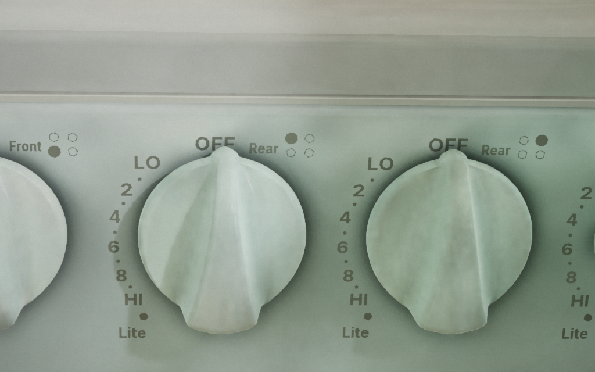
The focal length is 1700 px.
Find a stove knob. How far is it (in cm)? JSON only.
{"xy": [229, 258], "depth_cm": 49.5}
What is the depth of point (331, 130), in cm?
51.1
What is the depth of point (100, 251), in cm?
52.4
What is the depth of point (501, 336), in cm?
54.4
